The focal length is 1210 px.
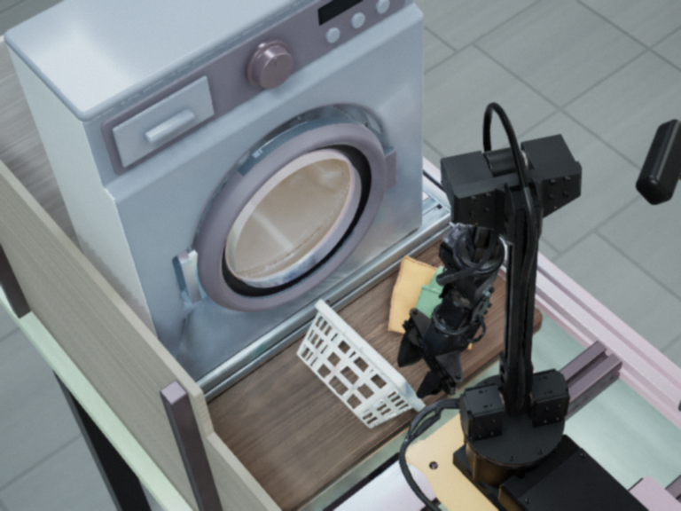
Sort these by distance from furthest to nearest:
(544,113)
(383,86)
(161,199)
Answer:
(544,113) → (383,86) → (161,199)

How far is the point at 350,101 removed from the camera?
1235mm

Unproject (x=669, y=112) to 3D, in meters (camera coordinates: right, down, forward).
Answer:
(0.770, -0.335, 2.819)

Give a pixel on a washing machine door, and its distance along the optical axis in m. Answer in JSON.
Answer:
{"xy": [294, 176], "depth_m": 1.247}

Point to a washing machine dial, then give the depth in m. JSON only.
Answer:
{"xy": [278, 66], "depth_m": 1.121}

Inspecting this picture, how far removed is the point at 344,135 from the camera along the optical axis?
122.4cm

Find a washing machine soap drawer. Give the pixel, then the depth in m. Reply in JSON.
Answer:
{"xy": [169, 117], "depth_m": 1.089}

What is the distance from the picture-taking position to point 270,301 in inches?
52.55

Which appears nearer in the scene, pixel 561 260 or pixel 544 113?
pixel 561 260

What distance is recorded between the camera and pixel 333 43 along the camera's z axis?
1183 mm

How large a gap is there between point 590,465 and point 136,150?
0.52 meters

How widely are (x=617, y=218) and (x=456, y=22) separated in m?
0.72

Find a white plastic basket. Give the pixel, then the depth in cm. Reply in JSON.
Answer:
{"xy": [369, 404], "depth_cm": 131.4}

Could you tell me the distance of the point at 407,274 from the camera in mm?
1484

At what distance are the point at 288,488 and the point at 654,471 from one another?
0.46 metres

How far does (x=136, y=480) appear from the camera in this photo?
2.13 m

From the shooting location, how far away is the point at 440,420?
1.52m

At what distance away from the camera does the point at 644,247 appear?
2.58 meters

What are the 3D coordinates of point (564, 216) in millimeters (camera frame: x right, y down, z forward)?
(492, -87, 2648)

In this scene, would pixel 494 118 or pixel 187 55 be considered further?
pixel 494 118

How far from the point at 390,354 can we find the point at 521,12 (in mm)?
1824
